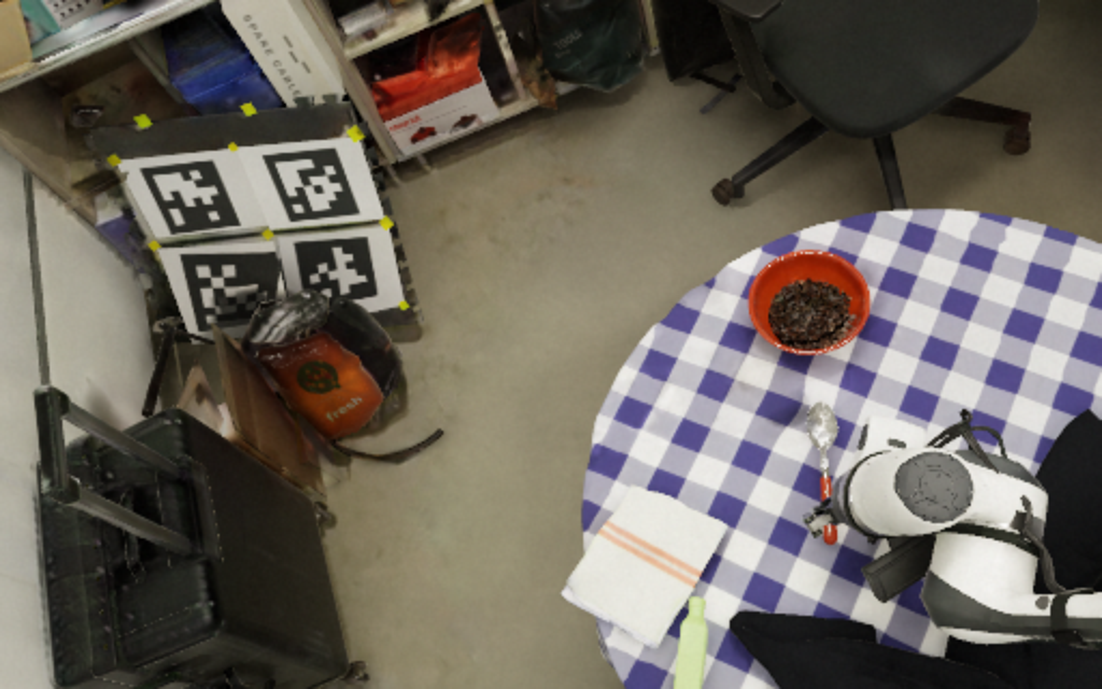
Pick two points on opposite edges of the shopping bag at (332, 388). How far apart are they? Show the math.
Real size ≈ 25.5 cm
Edges: (300, 415), (391, 342)
Size in the image = √((391 − 300)² + (415 − 342)²) = 117 px
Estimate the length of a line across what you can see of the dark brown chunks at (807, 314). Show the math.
Real size ≈ 11.4 cm
Edges: (768, 322), (849, 306)
Size in the image = √((849 − 768)² + (322 − 306)²) = 83 px
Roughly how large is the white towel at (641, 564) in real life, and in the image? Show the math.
Real size ≈ 18.0 cm
Edges: (610, 621), (677, 501)
Size in the image = √((677 − 610)² + (621 − 501)²) = 137 px
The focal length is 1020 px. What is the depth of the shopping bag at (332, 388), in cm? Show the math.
Distance from the camera = focal length × real size ÷ size in the image = 1020 × 25.5 ÷ 117 = 222.3 cm
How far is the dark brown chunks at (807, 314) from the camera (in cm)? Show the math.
Distance from the camera = focal length × real size ÷ size in the image = 1020 × 11.4 ÷ 83 = 140.1 cm
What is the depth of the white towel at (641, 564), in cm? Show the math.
Distance from the camera = focal length × real size ÷ size in the image = 1020 × 18.0 ÷ 137 = 134.0 cm
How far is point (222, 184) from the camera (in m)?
2.275
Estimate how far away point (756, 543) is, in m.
1.337
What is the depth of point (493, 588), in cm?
214.7
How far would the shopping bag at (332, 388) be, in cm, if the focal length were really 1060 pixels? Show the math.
Distance from the camera = focal length × real size ÷ size in the image = 1060 × 25.5 ÷ 117 = 231.0 cm
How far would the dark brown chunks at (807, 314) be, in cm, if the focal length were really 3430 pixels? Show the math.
Distance from the camera = focal length × real size ÷ size in the image = 3430 × 11.4 ÷ 83 = 471.1 cm
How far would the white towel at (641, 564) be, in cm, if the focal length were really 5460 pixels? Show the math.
Distance from the camera = focal length × real size ÷ size in the image = 5460 × 18.0 ÷ 137 = 717.4 cm
